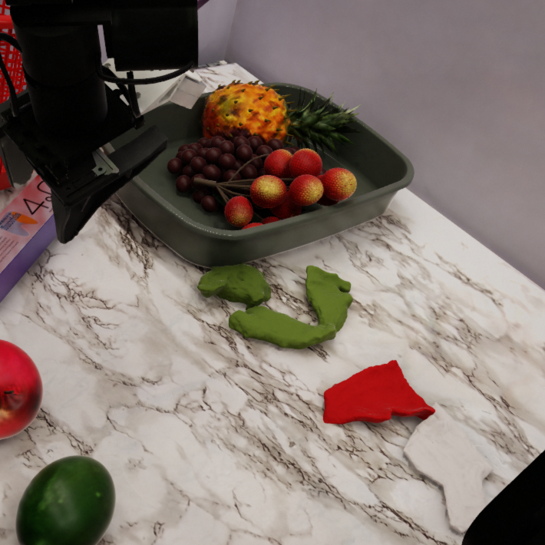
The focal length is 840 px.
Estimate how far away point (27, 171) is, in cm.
73.9
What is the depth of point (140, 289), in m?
0.856
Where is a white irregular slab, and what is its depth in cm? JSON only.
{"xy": [464, 472], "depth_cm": 72.9}
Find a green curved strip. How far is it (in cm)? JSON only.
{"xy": [331, 318], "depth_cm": 85.1}
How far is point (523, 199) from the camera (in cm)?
98.7
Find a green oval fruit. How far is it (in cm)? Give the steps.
Position in the image: (65, 512)
Edges: (33, 478), (98, 543)
Size in pixels = √((98 - 33)² + (543 - 478)²) = 92 px
Real size ≈ 6.5 cm
Depth = focal length × real size / size in pixels = 840 × 6.5 / 92 = 59.3 cm
